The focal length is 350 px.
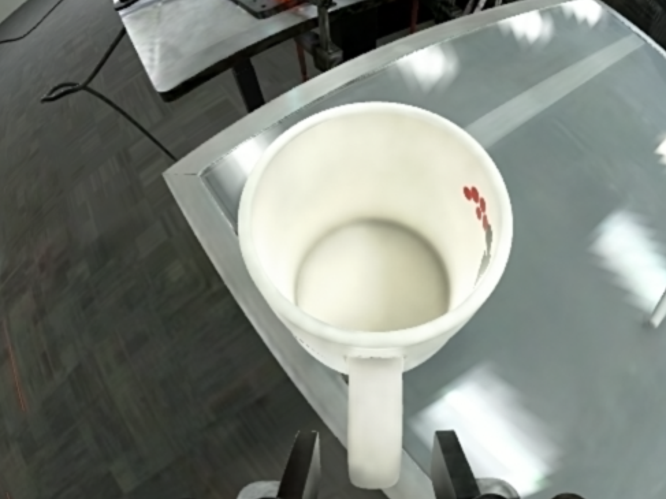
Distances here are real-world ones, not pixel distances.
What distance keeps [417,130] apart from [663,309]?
0.724ft

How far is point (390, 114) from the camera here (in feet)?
0.405

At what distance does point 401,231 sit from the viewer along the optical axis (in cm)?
21.0

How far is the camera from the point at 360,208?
0.658ft

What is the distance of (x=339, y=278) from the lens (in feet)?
0.662

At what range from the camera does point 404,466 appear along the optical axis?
0.164 metres

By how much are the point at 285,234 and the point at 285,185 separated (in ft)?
0.096

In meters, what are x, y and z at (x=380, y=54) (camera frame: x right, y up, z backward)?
(0.040, 0.178, -0.286)

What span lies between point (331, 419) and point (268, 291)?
0.115 meters

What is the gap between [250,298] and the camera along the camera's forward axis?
0.686ft

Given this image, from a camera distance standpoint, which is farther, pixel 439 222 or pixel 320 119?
pixel 439 222

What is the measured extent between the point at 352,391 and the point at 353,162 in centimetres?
9.9

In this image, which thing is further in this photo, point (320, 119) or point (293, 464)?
point (320, 119)

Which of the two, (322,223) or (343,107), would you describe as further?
(322,223)

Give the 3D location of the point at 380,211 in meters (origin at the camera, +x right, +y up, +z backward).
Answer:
(0.028, 0.022, -0.203)

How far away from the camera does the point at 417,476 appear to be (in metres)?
0.161

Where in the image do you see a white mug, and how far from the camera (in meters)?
(349, 233), 0.212 meters

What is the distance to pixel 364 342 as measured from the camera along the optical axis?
90 mm
